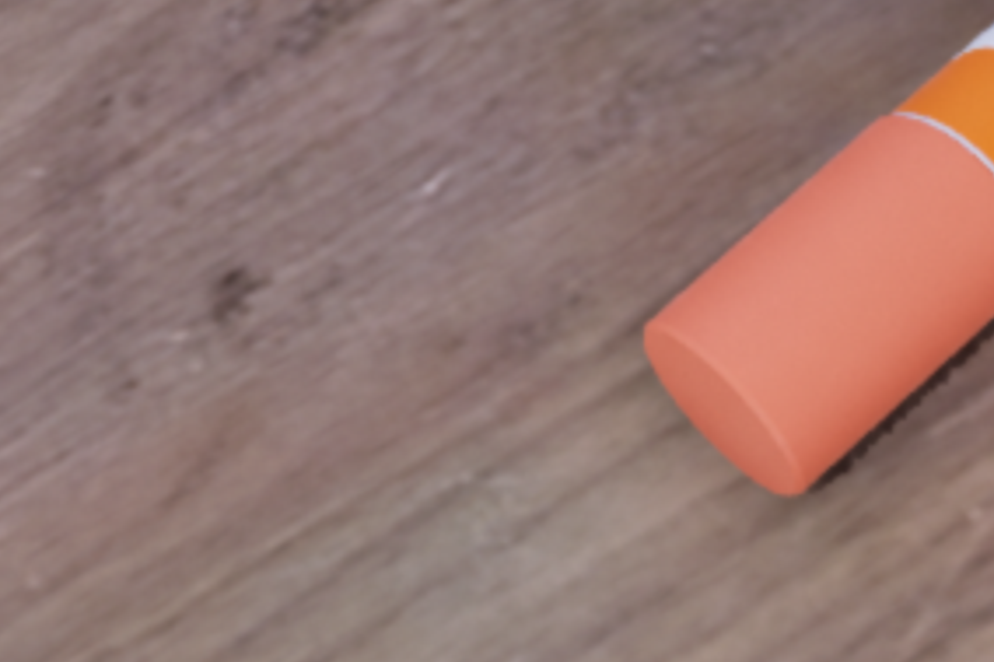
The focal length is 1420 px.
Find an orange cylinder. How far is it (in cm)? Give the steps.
Position in the image: (950, 243)
Edge pixels: (700, 430), (988, 168)
Size in pixels = √((988 - 700)² + (430 - 168)²) = 389 px
Real size ≈ 4.1 cm
Depth = focal length × real size / size in pixels = 1420 × 4.1 / 389 = 15.0 cm
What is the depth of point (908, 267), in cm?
14.5
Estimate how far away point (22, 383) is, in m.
0.18
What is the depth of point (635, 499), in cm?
16.4
